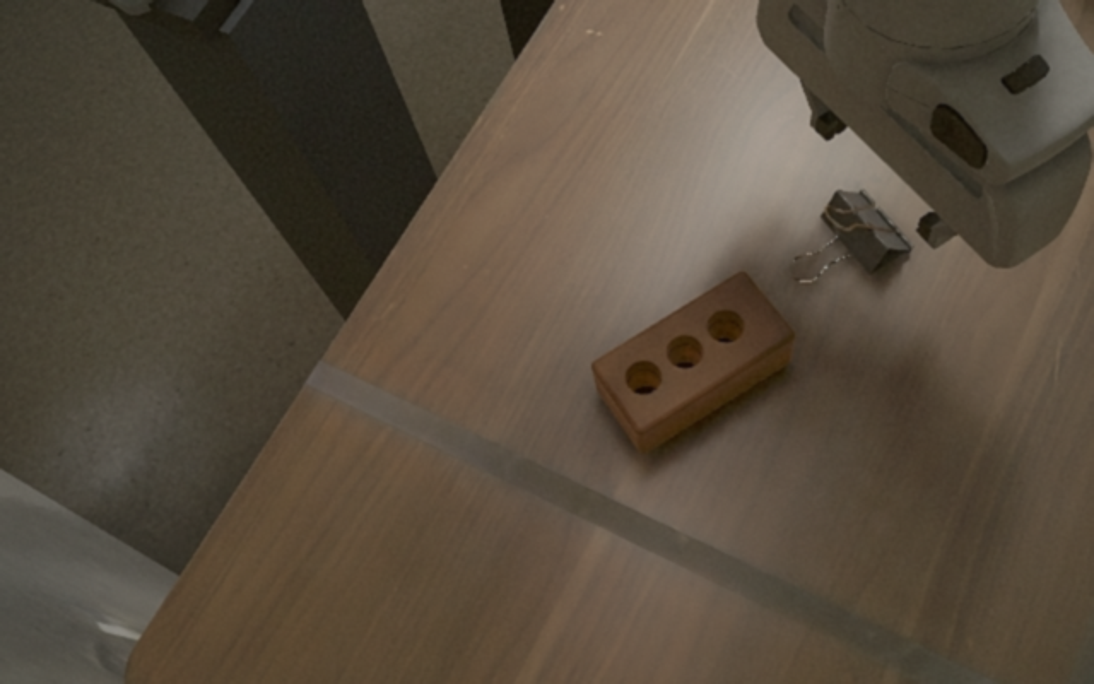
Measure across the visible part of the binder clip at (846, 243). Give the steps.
Real span: about 7.1 cm
Endpoints: (803, 283), (883, 211)
Span in pixels = sqrt((883 - 803)^2 + (283 - 211)^2) = 108 px
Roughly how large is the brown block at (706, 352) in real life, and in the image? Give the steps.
Real span: about 11.3 cm
Endpoints: (612, 411), (775, 309)
Span in pixels = sqrt((775 - 612)^2 + (411 - 309)^2) = 192 px
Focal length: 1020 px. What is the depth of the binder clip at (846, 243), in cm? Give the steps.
Depth = focal length * real span / span in pixels = 1020 * 7.1 / 108 = 67.1 cm
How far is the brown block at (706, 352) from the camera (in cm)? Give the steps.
Depth = focal length * real span / span in pixels = 1020 * 11.3 / 192 = 60.0 cm
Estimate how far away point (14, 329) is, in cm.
176.8
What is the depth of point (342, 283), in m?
1.26
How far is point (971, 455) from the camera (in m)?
0.58
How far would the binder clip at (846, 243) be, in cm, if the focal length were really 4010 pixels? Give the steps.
Depth = focal length * real span / span in pixels = 4010 * 7.1 / 108 = 263.6 cm
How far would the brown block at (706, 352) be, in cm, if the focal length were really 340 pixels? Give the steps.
Depth = focal length * real span / span in pixels = 340 * 11.3 / 192 = 20.0 cm
